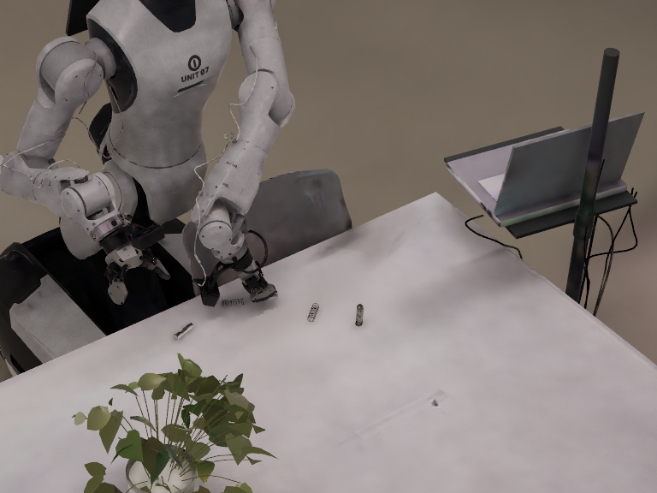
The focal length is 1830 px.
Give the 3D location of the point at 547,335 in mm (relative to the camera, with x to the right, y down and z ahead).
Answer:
(504, 205, 4201)

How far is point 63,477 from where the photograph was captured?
3.79 metres

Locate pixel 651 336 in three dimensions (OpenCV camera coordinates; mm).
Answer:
(943, 263, 5337)

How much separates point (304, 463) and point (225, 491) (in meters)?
0.36

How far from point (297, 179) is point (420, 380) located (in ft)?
2.05

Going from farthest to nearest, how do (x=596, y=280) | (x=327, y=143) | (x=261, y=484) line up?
(x=327, y=143) → (x=596, y=280) → (x=261, y=484)

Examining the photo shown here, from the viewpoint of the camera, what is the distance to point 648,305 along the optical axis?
544.2cm

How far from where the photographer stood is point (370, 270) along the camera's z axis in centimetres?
435.1

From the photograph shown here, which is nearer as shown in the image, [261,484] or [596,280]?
[261,484]

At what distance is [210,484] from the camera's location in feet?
12.45

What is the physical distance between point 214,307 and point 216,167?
351 mm

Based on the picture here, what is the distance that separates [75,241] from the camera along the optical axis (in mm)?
4764

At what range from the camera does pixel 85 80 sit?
4016mm

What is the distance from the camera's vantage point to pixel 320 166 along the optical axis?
232.30 inches

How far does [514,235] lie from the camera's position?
4.27 metres

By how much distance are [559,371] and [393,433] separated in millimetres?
436

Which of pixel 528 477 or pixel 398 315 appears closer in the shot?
pixel 528 477

